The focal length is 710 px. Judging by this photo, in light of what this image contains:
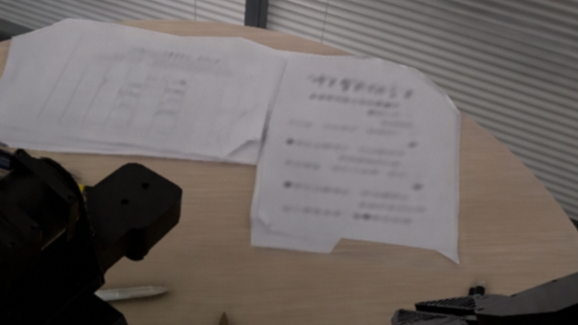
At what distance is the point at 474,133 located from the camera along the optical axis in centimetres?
84.9

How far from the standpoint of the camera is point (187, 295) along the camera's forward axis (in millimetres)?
651

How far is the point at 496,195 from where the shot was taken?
30.69 inches

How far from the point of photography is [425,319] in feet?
1.384

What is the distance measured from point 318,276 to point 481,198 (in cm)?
21.2

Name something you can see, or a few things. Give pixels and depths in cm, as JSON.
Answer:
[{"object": "pale grey-white pen", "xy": [119, 295], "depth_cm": 63.6}, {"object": "printed sheet", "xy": [336, 129], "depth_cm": 82.4}]

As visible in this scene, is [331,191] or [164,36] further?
[164,36]

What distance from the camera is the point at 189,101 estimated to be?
0.841m

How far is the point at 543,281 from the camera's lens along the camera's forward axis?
0.702 metres

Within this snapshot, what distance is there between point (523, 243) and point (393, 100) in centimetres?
23.8

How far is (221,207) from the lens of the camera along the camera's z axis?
73.1 centimetres

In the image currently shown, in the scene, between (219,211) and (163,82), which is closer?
(219,211)

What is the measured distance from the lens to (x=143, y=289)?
641 mm

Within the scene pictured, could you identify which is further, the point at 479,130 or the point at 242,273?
the point at 479,130

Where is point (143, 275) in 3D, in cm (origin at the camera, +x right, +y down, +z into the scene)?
(-13.5, 10.5, 66.2)

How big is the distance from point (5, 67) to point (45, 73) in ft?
0.163

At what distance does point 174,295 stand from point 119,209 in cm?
23.7

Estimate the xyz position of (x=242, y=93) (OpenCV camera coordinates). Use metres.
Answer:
(-0.056, -0.084, 0.860)
